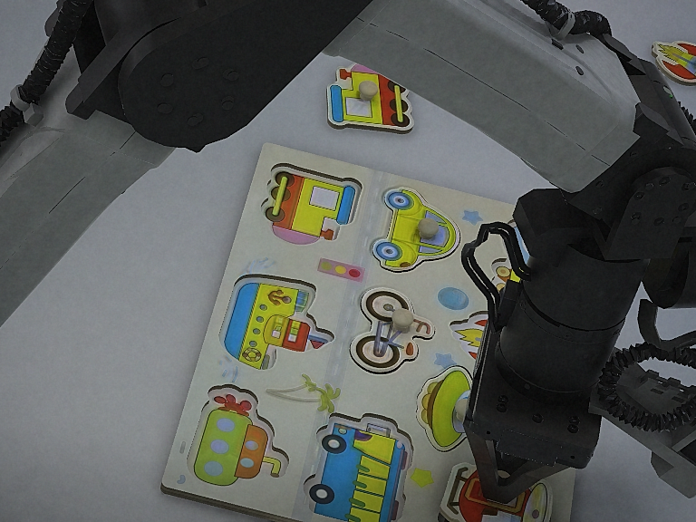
Q: Can you tell how far pixel <294, 506> is from the camera? No need to be exact.
A: 1.3 m from the camera.
Q: Can you tell how far pixel <410, 483> is from the camera? No need to be exact.
A: 1.3 m from the camera.
Q: Can you tell how far pixel <401, 397> is from the camera? No need to be exact.
A: 1.4 m from the camera.
